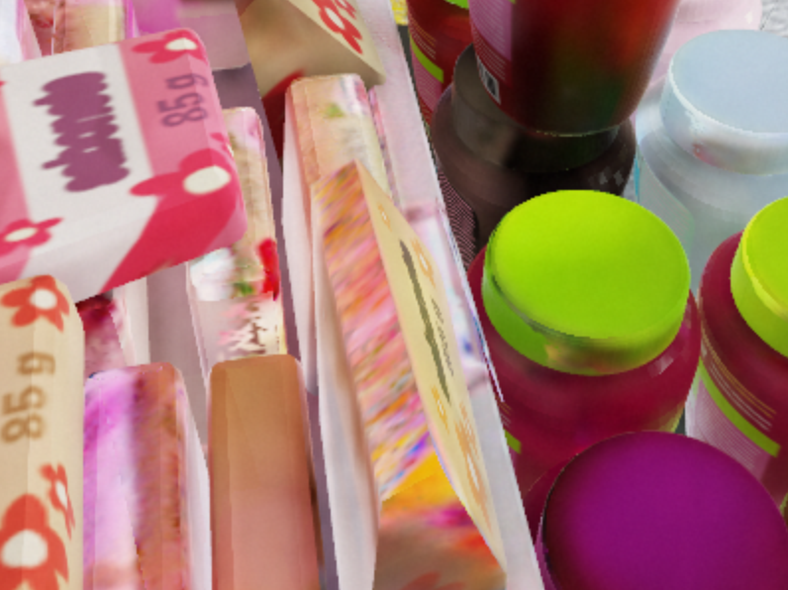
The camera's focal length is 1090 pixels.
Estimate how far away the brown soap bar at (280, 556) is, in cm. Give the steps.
Physical size ≈ 2.3 cm
Edge pixels: (212, 564), (322, 552)
Size in the image = sqrt((322 - 212)^2 + (564 - 552)^2) = 111 px
Distance from the camera = focal length * physical size / size in the image = 1090 * 2.3 / 111 = 22.6 cm
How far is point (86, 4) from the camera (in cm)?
35.5
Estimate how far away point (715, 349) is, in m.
0.479
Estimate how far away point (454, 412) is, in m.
0.220
